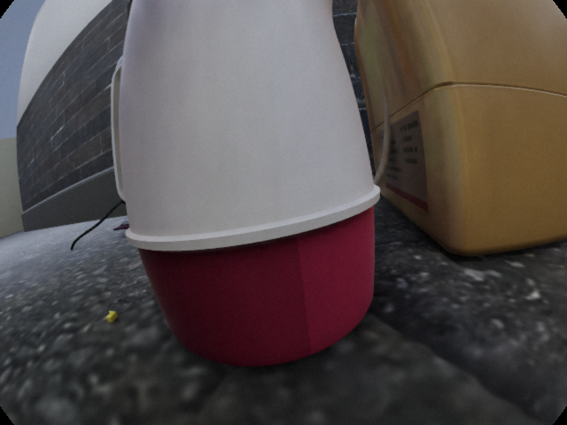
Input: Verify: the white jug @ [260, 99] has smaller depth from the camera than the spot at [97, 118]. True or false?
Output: True.
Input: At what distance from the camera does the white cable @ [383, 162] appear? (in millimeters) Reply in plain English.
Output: That's 260 mm.
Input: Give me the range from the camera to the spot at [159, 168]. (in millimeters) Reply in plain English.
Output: Somewhere near 72 mm.
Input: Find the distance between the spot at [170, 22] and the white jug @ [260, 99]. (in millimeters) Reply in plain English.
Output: Roughly 52 mm.
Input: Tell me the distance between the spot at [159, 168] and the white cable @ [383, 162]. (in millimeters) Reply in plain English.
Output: That's roughly 251 mm.
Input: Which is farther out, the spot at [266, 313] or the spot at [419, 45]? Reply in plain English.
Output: That would be the spot at [419, 45].
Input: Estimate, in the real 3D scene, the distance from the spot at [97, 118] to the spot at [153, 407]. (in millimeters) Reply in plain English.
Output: My estimate is 1349 mm.
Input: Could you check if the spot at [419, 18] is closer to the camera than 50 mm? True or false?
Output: False.
